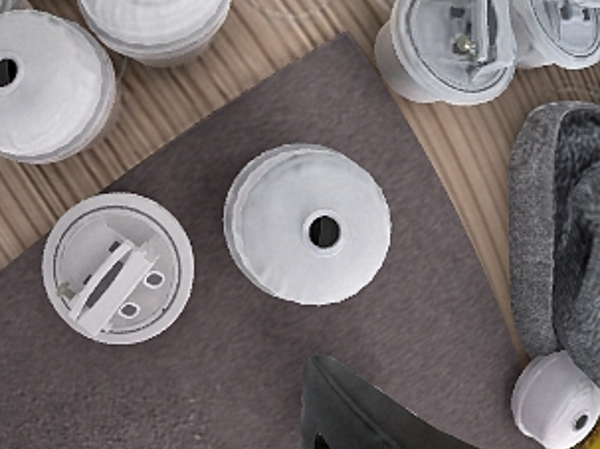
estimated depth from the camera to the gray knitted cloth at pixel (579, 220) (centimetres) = 19.1
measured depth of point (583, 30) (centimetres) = 16.5
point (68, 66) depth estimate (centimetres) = 11.1
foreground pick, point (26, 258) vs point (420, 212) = point (26, 258)
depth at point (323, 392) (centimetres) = 7.2
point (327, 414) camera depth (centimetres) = 6.9
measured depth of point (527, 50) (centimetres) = 18.2
